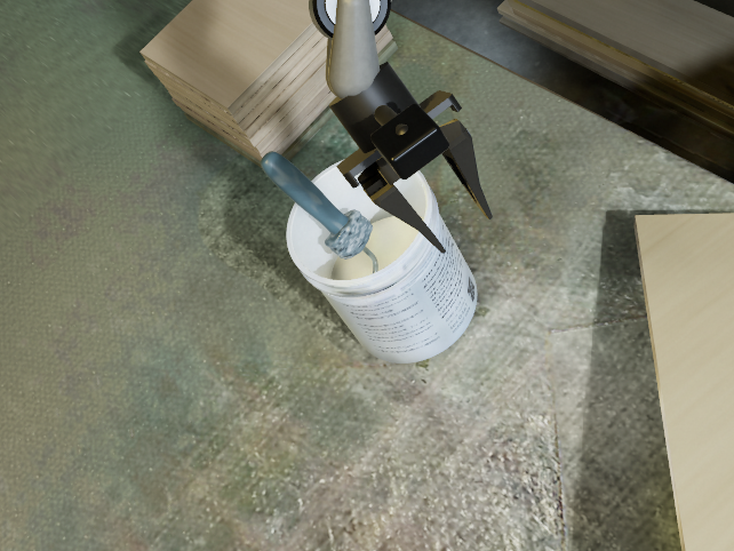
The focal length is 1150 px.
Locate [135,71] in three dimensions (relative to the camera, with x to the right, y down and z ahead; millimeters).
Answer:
(-345, -304, 1711)

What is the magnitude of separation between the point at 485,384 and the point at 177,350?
0.40 m

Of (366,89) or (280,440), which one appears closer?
(366,89)

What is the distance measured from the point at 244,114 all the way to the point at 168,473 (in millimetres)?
443

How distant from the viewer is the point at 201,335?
139.8 cm

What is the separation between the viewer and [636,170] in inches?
50.94

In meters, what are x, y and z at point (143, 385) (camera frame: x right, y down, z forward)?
(-0.270, 0.133, 1.390)

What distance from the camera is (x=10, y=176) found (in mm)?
1686

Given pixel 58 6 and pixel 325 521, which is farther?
pixel 58 6

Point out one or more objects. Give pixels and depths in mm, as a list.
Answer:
- paint roller (288, 175): 1170 mm
- plywood blank (247, 38): 1449 mm

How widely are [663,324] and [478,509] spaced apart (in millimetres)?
262

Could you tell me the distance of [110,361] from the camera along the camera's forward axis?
56.25 inches

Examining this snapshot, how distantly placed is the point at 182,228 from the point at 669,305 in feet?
2.21

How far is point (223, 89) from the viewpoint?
1.41m

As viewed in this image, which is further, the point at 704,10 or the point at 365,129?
the point at 704,10

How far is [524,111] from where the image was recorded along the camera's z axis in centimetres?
140.0

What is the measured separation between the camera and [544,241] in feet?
4.23

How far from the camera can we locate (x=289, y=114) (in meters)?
1.46
